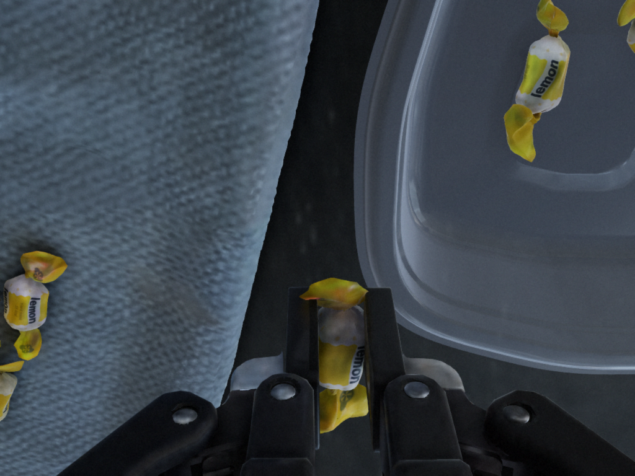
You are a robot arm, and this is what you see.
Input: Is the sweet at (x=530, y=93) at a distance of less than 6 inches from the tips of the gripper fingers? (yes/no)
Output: yes
